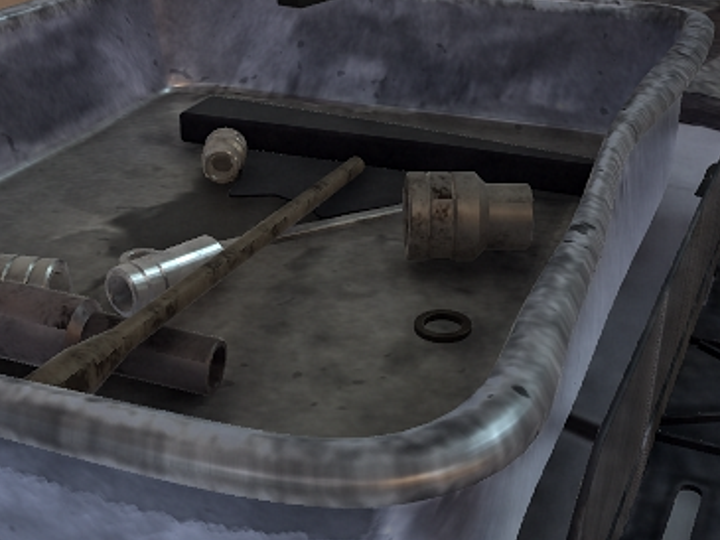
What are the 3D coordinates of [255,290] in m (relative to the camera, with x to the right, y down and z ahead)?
(-0.035, 0.007, 0.357)

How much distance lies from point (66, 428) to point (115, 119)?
361 mm

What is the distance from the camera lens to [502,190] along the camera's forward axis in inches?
14.55

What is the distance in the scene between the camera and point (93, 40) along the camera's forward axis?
0.50 metres

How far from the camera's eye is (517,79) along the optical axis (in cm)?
50.6

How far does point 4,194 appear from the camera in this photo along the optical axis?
16.99 inches

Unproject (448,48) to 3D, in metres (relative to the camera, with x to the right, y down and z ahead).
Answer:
(0.042, -0.105, 0.512)

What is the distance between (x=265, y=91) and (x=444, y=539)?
39.6cm

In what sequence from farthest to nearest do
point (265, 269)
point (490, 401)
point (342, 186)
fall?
point (342, 186), point (265, 269), point (490, 401)

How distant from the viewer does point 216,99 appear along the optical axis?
19.80 inches

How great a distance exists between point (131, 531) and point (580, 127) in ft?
1.16

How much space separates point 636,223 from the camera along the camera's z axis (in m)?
0.37

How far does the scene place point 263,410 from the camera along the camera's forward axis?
0.29 meters

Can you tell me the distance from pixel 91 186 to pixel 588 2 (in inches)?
9.14

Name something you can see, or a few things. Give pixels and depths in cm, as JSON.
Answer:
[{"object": "small washer", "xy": [431, 336], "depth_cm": 32.6}, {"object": "long rusty rod", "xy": [60, 373], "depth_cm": 24.6}, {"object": "stained metal socket", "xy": [462, 229], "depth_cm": 36.2}, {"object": "small metal socket", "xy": [217, 162], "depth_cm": 44.3}]

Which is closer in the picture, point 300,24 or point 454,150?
point 454,150

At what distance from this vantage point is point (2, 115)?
1.461ft

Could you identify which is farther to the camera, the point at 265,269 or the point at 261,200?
the point at 261,200
